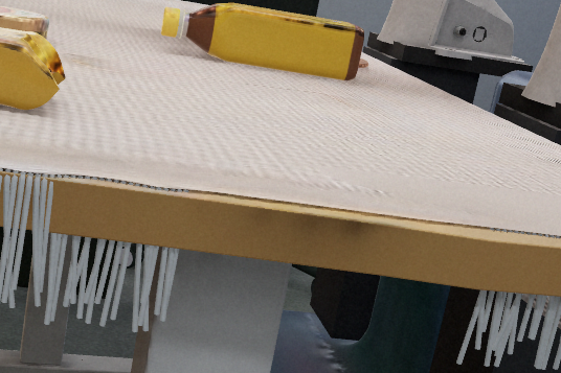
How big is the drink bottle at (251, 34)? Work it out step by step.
True span ≈ 18.9 cm
Edges: (179, 23), (360, 53)
Span in pixels = √((360 - 179)² + (53 - 23)²) = 183 px
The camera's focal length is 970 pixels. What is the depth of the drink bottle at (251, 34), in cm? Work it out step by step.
Distance from the camera = focal length · true span / span in pixels = 970 · 18.9 / 183 = 100.2 cm
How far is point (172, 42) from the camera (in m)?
1.090
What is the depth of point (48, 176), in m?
0.449
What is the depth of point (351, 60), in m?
0.997
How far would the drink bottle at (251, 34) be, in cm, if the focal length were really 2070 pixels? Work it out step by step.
Distance from the camera = focal length · true span / span in pixels = 2070 · 18.9 / 183 = 213.8 cm
